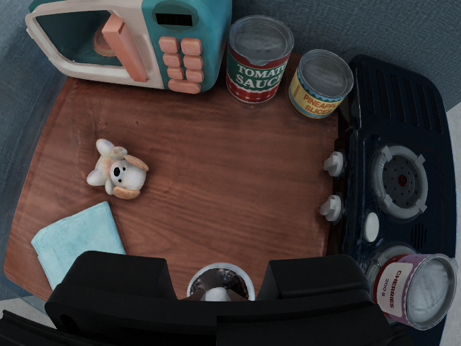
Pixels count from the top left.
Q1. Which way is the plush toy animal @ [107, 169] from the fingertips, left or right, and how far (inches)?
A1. 4.5 in to the left

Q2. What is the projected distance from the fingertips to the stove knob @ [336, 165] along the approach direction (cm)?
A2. 12.5 cm

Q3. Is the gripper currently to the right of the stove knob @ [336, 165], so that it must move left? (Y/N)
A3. N

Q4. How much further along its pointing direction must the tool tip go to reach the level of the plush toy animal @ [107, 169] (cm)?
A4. 12.6 cm

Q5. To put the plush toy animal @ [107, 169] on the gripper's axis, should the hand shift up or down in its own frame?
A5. up

